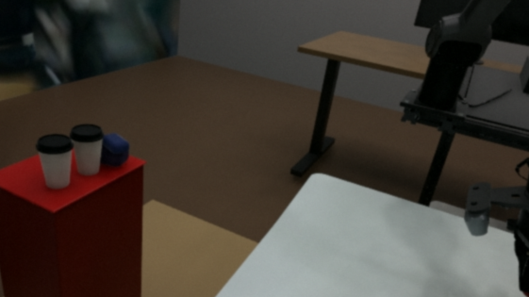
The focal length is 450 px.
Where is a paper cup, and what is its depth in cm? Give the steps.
Pixel: (50, 156)
Edge pixels: (54, 134), (54, 188)
Span in the image = 188 − 134 = 54 px
True span ≈ 13.2 cm
Distance = focal length × true span ÷ span in the image = 450 × 13.2 ÷ 54 = 110.0 cm
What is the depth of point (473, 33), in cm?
79.7
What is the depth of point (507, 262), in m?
0.74
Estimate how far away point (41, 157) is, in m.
1.04
